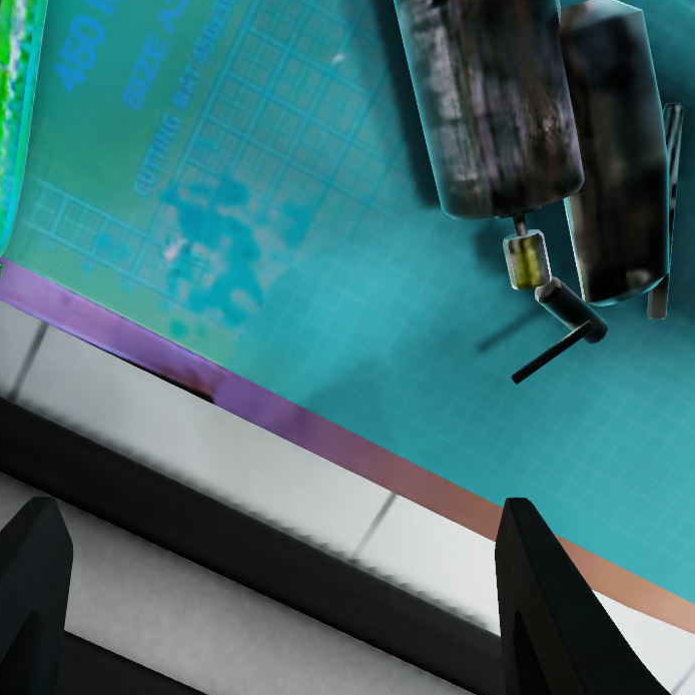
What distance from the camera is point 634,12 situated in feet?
0.480

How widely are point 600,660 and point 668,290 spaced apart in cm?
11.9

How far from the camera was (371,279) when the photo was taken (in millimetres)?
189

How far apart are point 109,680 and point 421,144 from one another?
42.2 centimetres

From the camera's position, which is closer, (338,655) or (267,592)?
(338,655)

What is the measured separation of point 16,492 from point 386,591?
271mm

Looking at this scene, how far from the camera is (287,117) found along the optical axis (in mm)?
179

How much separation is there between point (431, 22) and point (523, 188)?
0.110 ft

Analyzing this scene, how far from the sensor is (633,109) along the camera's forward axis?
0.499 ft

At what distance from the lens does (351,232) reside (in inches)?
7.32

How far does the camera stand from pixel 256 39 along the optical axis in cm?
17.5

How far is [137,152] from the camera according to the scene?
0.597 feet

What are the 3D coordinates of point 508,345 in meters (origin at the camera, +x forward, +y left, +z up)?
(0.193, -0.037, 0.000)

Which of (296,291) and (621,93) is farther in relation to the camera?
(296,291)

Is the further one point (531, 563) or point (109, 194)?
point (109, 194)

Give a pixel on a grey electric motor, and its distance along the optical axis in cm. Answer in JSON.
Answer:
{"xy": [511, 143], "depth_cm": 15.0}

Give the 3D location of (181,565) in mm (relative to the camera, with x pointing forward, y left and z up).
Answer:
(535, 107, -140)

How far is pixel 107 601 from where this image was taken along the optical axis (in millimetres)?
493
